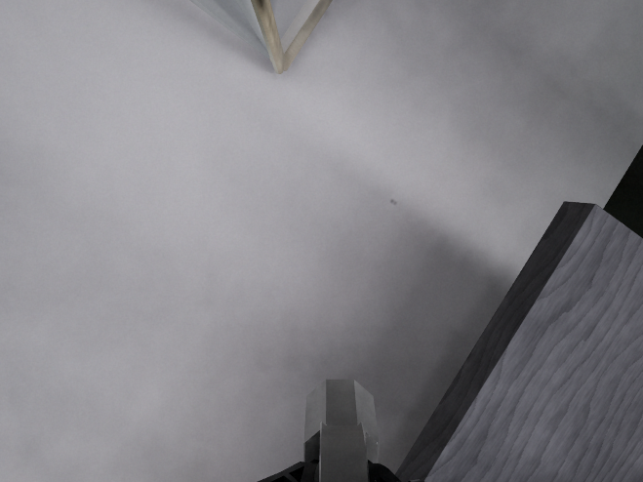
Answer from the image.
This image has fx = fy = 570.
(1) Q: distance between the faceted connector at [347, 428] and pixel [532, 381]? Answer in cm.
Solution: Roughly 8.3cm.
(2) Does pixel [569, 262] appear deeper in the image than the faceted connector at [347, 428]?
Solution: Yep.
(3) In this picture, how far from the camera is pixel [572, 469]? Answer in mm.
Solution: The depth is 180mm.
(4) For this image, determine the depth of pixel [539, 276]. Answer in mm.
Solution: Somewhere near 176mm.
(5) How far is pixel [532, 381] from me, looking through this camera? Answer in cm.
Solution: Its depth is about 17.4cm.
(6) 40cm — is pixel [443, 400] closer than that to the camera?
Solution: Yep.
